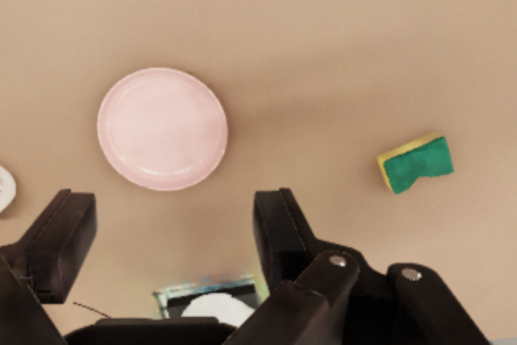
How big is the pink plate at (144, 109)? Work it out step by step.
Physical span ≈ 19.9 cm
Edge pixels: (98, 129), (226, 129)
Span in pixels = 226 - 98 = 128 px
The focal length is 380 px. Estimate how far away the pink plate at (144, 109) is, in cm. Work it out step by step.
Depth = focal length · physical span / span in pixels = 380 · 19.9 / 128 = 59.1 cm
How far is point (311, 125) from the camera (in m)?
0.609
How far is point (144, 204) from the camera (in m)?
0.662
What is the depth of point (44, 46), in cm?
55.7
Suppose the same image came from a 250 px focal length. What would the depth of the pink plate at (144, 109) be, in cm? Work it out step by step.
Depth = focal length · physical span / span in pixels = 250 · 19.9 / 128 = 38.9 cm
